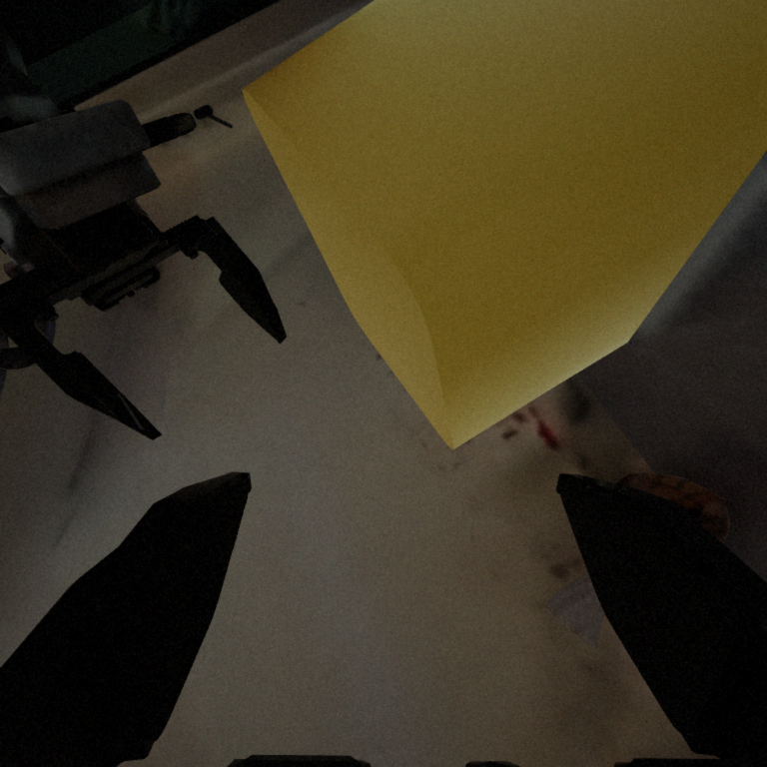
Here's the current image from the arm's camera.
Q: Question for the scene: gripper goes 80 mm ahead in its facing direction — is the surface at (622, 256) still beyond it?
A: No
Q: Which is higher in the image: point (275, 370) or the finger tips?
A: Point (275, 370)
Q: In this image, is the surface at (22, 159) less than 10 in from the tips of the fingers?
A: Yes
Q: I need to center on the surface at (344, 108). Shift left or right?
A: left
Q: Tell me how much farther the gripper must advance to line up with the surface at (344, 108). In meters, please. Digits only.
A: 0.068
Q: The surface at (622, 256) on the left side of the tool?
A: No
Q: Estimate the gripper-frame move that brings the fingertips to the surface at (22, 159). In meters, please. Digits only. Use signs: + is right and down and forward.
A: [-0.118, -0.084, 0.047]
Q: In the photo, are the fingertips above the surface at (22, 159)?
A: No
